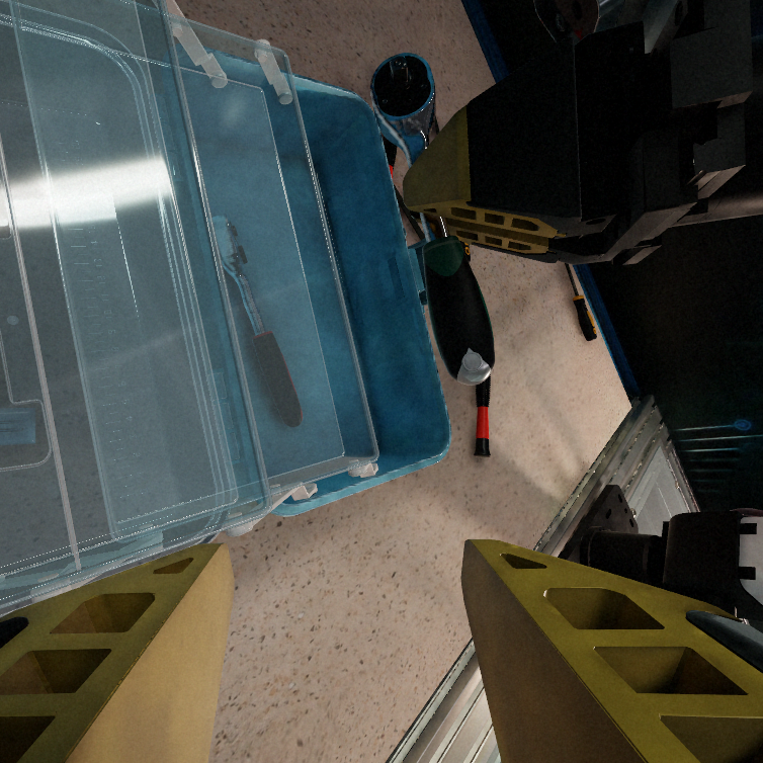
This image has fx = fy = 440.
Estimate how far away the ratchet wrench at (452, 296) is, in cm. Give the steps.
Actual span ~ 2.2 cm
Opposite edges: (427, 303), (480, 290)
Span in the image = sqrt((480 - 427)**2 + (303 - 290)**2) = 55 px
Distance = focal length * actual span / span in the image = 440 * 2.2 / 55 = 17.6 cm
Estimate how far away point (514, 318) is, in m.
0.50
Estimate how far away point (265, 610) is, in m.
0.29
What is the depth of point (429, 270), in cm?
18.8
